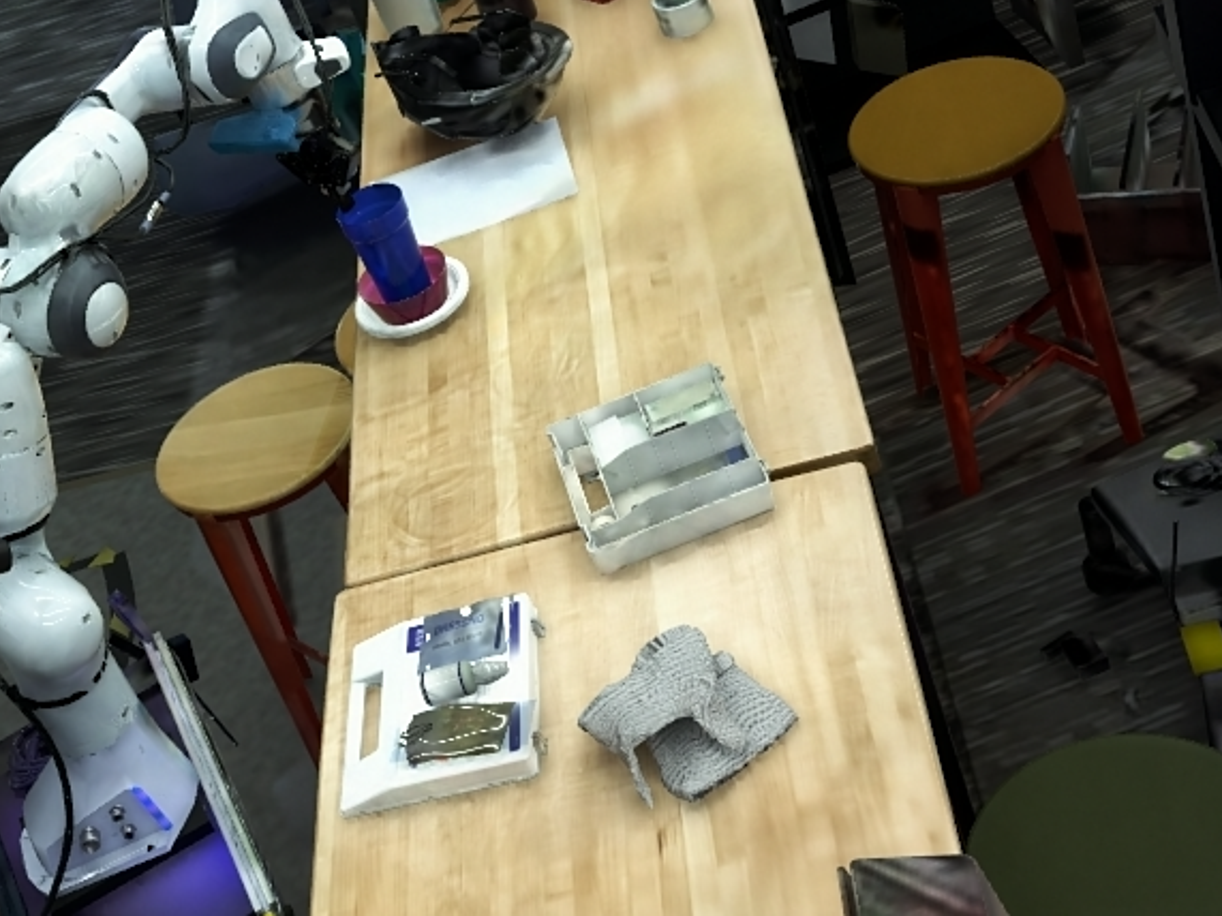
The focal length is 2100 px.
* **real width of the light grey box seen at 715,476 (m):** 0.20
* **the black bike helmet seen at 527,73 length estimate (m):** 0.25
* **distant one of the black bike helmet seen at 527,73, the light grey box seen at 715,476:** black bike helmet
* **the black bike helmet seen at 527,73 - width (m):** 0.18
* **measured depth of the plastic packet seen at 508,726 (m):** 2.03
